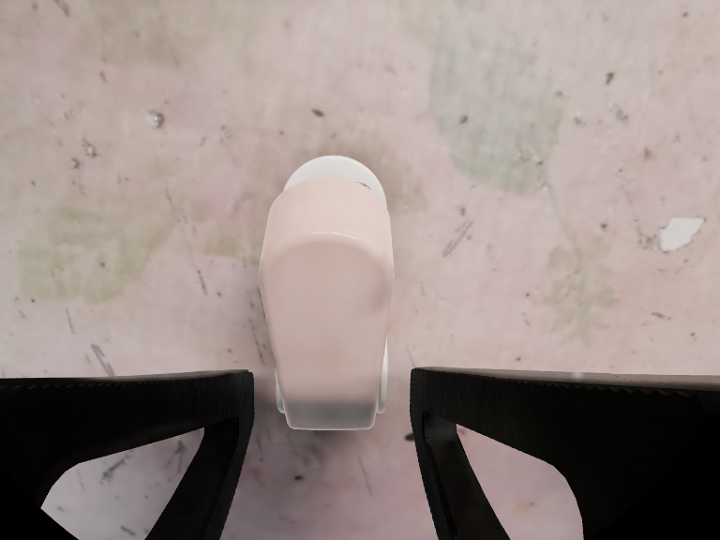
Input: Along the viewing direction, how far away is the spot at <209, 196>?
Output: 9.5 cm, roughly.
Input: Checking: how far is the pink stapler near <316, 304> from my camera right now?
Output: It's 5.4 cm away.
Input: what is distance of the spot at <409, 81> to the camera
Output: The depth is 9.0 cm.
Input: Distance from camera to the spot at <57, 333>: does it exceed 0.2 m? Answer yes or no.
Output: no
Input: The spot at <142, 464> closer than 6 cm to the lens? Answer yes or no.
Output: no
